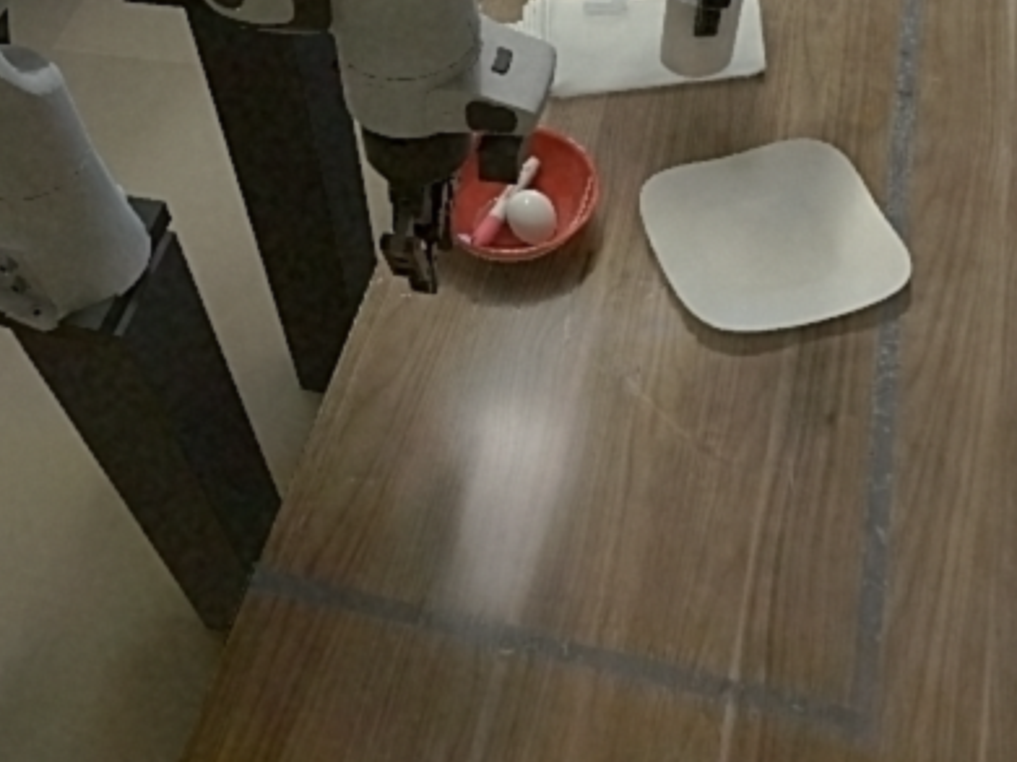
Can you estimate how wide the white dish actually is, in m?

0.213 meters

